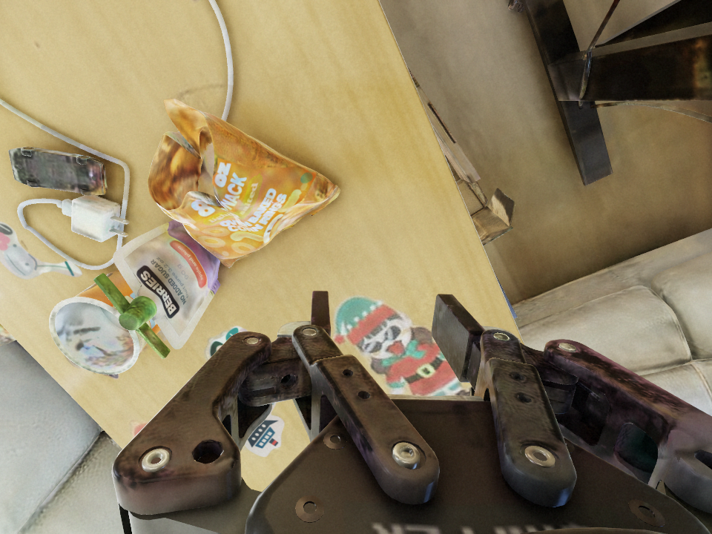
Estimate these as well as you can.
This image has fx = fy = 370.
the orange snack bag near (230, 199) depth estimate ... 225 millimeters
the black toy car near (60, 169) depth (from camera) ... 281 millimeters
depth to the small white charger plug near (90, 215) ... 292 millimeters
